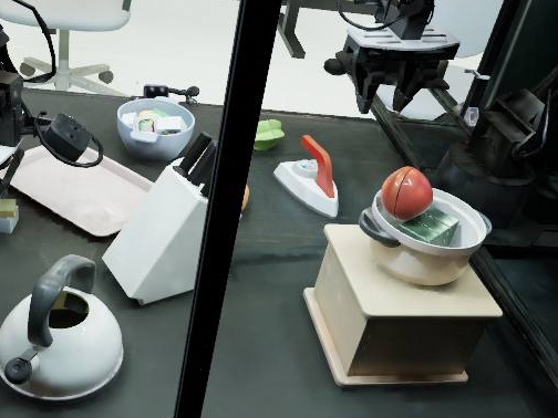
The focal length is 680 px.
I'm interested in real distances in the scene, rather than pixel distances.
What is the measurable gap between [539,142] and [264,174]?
387mm

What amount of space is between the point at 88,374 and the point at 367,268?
0.30 m

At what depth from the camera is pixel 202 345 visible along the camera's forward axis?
519mm

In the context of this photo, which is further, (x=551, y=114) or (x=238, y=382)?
(x=551, y=114)

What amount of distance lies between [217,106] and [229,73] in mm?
831

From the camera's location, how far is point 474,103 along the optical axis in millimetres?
1327

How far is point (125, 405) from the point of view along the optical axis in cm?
63.8

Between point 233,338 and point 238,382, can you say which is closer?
point 238,382

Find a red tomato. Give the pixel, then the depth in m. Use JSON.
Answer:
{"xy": [415, 187], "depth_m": 0.708}

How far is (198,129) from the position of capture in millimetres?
1137

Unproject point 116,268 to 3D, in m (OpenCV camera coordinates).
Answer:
(-0.185, 0.067, 0.756)

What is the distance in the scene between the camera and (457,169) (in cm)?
98.7

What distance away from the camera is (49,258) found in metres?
0.79

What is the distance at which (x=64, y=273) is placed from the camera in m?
0.60

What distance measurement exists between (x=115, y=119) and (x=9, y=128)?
0.38 metres

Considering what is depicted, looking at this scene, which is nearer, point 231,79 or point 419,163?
point 231,79

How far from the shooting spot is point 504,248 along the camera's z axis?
97.7 centimetres

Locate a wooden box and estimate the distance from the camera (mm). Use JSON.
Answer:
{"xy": [370, 351], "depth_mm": 704}

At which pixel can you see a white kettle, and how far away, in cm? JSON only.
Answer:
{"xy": [85, 356], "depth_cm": 61.2}

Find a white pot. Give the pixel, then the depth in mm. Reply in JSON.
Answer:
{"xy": [402, 261], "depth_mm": 698}

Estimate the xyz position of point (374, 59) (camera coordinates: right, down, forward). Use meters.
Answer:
(0.115, -0.184, 0.852)
